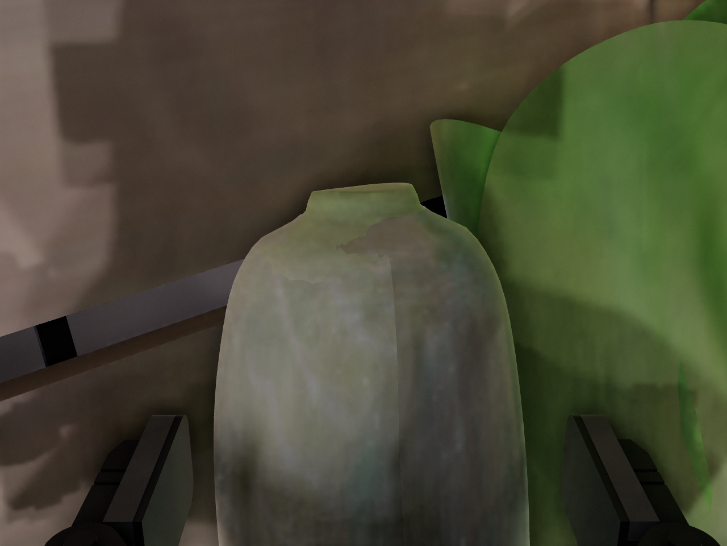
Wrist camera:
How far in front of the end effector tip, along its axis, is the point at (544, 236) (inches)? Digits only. 0.3
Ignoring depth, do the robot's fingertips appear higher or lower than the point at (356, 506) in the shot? Higher
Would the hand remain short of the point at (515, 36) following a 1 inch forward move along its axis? Yes
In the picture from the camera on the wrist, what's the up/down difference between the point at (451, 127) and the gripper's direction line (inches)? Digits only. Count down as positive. -2.5
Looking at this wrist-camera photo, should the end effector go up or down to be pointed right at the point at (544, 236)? up
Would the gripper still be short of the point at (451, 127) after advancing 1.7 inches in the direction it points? No
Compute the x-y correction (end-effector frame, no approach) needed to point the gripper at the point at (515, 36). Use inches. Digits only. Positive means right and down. (1.4, -3.1)
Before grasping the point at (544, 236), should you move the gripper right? Yes
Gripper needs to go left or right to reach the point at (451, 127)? right
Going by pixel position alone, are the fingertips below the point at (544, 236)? Yes
